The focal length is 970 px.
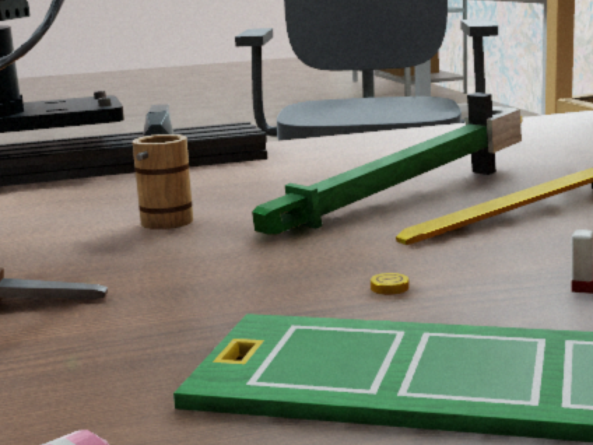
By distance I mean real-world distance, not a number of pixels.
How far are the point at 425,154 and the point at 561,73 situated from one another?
1.206 meters

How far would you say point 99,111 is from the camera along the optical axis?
2.232 feet

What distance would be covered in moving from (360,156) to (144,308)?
12.80 inches

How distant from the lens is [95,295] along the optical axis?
432 mm

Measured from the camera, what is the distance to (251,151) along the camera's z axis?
0.713 meters

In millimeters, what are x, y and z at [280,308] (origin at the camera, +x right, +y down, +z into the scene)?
(-7, 36, 409)

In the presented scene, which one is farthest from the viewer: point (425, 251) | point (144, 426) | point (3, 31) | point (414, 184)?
point (3, 31)

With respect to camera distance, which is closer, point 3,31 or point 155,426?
point 155,426

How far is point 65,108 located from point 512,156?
1.047ft

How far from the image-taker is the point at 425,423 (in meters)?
0.296

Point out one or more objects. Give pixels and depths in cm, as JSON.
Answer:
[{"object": "cup", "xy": [161, 193], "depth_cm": 53.5}, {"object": "coin", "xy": [402, 281], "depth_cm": 41.9}, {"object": "mast", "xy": [293, 209], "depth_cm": 51.7}]

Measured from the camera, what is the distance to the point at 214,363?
341 millimetres

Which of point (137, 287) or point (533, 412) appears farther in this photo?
point (137, 287)

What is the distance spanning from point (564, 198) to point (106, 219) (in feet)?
0.879

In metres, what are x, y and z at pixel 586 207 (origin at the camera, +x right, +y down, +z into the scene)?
(0.163, -0.008, 0.539)

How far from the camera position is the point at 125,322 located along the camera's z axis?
0.403 m

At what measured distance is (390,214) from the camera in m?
0.547

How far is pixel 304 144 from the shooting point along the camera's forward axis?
2.511 ft
